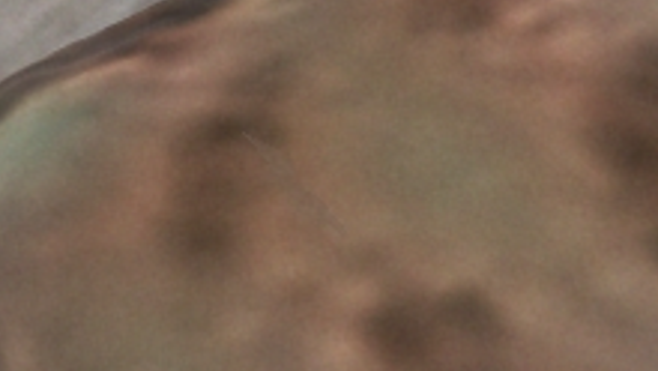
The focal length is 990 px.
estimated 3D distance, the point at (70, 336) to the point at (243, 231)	1.3 cm.
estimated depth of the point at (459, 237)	6.7 cm.
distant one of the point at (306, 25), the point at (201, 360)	The point at (306, 25).
